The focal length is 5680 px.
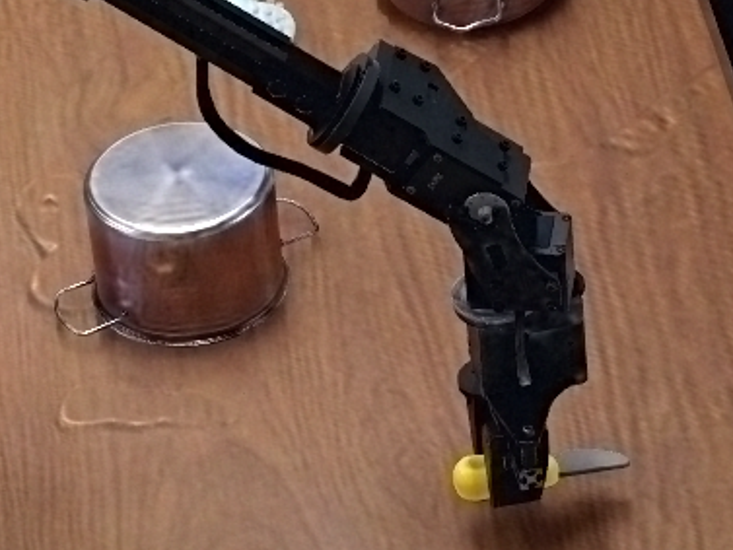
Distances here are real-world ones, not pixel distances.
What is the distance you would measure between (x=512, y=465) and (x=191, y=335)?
0.237 m

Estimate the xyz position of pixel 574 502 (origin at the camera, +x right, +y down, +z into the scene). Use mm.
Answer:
(95, 103, 2585)

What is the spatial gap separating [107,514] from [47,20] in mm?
399

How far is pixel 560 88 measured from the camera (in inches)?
111.69

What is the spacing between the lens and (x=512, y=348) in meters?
2.504

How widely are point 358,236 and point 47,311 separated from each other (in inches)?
6.15

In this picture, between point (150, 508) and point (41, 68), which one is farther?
point (41, 68)

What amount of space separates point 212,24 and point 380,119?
0.275 feet

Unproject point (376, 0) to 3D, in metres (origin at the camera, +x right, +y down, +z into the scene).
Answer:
(0.005, -0.140, 2.909)

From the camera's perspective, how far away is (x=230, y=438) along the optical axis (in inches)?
103.95

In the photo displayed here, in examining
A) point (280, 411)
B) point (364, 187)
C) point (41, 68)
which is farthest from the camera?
point (41, 68)

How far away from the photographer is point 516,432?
2495mm

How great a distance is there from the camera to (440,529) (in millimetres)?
2577

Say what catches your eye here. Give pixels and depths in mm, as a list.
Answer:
- toy knife (580,461): 2570 mm

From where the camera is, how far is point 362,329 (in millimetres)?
2697

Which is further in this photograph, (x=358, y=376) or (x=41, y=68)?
(x=41, y=68)

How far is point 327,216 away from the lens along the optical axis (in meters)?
2.769

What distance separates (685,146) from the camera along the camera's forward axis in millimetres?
2791
